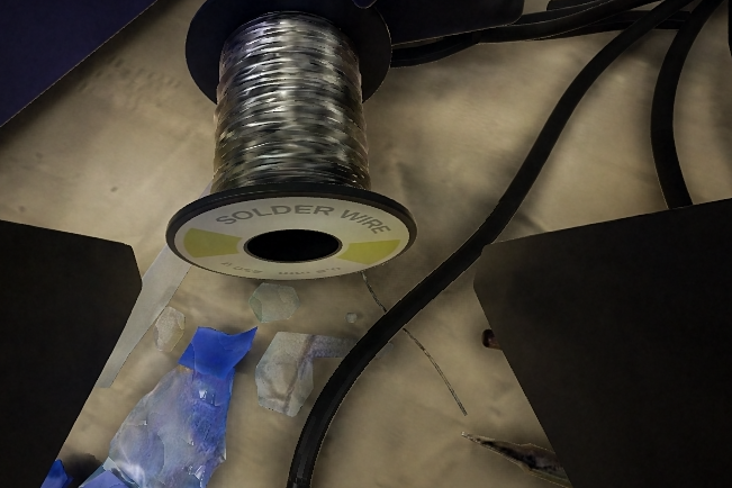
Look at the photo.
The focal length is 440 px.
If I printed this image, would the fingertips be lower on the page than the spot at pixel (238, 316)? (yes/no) no
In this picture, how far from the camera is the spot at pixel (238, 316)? 4.9 inches
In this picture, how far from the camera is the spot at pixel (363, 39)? 4.5 inches
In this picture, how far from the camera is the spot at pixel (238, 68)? 4.1 inches
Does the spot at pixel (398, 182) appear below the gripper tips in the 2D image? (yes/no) no
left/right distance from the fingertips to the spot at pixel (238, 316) left: 0.8 inches
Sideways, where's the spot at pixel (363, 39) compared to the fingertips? right: 0.6 inches
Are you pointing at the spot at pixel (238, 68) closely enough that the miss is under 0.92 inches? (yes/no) no
